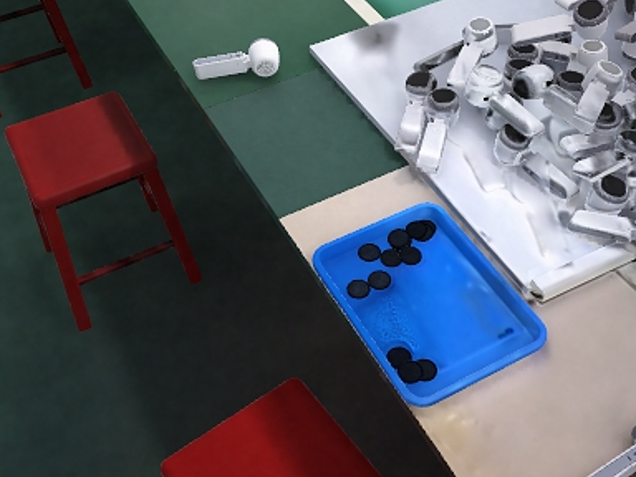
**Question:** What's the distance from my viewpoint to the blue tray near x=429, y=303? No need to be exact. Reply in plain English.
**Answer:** From the viewpoint of this photo, the blue tray near x=429, y=303 is 1.2 meters away.

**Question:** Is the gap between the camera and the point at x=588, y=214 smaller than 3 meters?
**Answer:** Yes

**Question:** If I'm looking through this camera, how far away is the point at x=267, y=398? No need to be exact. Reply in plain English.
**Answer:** The distance between the lens and the point at x=267, y=398 is 1.5 meters.

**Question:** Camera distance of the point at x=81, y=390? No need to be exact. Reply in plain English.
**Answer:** From the lens, the point at x=81, y=390 is about 2.1 meters away.

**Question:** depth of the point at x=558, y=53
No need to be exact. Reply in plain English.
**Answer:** The distance from the camera to the point at x=558, y=53 is 1.6 meters.

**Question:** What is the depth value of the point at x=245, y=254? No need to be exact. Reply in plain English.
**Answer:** The point at x=245, y=254 is at a depth of 2.3 meters.

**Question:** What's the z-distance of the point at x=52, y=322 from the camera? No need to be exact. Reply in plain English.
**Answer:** The point at x=52, y=322 sits 2.2 meters from the camera.

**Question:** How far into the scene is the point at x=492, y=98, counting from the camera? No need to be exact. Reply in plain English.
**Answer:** From the viewpoint of this photo, the point at x=492, y=98 is 1.4 meters away.

